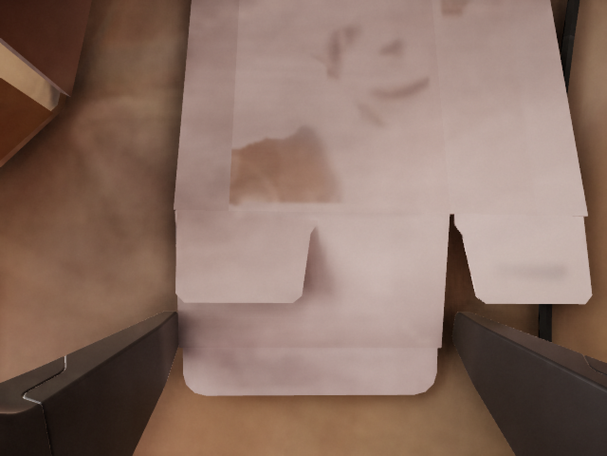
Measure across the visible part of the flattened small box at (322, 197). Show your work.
Actual size ≈ 12.5 cm
Edge pixels: (174, 198), (584, 196)
Size in the image = √((584 − 174)² + (198 − 196)²) = 410 px
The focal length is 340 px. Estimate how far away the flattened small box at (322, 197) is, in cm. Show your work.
Depth = focal length × actual size ÷ size in the image = 340 × 12.5 ÷ 410 = 10.4 cm
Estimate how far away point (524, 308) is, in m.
0.11
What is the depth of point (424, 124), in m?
0.11
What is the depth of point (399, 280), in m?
0.10
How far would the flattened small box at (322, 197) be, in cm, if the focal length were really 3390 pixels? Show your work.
Depth = focal length × actual size ÷ size in the image = 3390 × 12.5 ÷ 410 = 103.4 cm
